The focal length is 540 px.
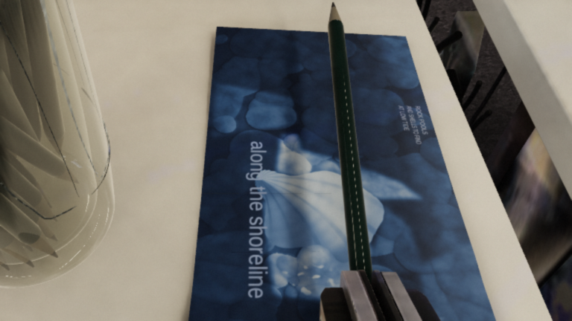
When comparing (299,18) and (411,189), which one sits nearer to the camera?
(411,189)

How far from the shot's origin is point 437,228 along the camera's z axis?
218 mm

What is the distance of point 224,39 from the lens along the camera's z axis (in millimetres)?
283

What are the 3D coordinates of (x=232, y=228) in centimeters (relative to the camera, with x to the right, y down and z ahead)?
(-2.1, 2.7, 21.4)

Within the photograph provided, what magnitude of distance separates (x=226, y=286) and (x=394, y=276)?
2.68 inches

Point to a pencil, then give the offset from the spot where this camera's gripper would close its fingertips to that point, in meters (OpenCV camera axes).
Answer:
(353, 198), offset (-0.001, -0.030, 0.022)

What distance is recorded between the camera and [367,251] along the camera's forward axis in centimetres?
17.6

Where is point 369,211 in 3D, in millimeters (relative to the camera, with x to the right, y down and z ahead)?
(34, 21, 222)

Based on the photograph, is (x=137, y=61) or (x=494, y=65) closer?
(x=137, y=61)

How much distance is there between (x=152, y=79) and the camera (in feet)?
0.878

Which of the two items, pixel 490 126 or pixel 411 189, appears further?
pixel 490 126

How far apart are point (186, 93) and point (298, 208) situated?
0.278 ft

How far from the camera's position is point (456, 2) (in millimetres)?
1582

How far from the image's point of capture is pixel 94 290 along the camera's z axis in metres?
0.197

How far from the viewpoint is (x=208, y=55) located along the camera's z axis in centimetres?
28.1

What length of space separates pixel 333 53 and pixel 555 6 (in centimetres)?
14.6

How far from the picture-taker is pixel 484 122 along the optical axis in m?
1.284

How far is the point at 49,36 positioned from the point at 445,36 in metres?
1.467
